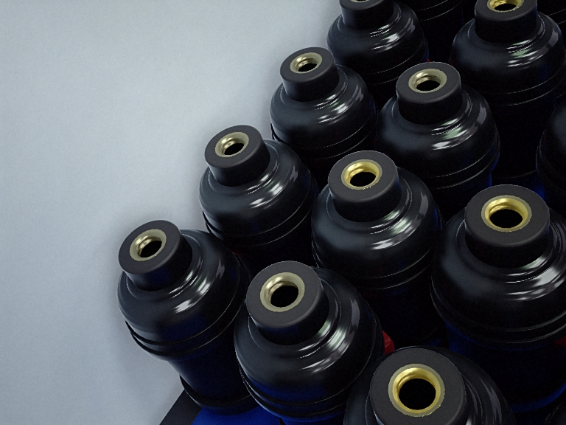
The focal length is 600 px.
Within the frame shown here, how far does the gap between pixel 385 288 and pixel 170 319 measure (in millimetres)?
62

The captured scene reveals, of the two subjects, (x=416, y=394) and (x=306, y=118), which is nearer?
(x=416, y=394)

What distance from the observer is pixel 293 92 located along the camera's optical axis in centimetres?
20.7

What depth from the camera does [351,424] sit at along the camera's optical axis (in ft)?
0.441

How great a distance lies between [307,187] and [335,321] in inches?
2.39

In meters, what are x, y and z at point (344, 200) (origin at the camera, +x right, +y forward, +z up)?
(0.017, 0.162, 0.003)

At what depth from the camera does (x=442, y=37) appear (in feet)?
0.850

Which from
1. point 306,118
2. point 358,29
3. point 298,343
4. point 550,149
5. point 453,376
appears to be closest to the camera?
point 453,376

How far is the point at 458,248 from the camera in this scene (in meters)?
0.153

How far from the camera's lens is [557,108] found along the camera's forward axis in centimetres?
17.8

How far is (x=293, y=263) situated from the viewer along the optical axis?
0.499 feet

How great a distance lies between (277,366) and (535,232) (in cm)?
6.9

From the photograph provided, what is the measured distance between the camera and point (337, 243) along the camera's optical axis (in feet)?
0.553

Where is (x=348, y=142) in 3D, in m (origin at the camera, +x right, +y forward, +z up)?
(0.023, 0.211, 0.024)

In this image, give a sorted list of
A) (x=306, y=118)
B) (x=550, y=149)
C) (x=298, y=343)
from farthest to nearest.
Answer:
(x=306, y=118) > (x=550, y=149) > (x=298, y=343)

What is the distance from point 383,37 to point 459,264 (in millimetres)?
106

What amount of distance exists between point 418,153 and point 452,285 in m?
0.049

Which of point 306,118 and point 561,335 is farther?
point 306,118

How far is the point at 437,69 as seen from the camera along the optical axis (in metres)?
0.185

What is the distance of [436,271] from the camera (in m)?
0.158

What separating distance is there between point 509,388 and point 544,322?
1.52 inches

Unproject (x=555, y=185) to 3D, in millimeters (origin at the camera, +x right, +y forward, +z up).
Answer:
(81, 177, 8)
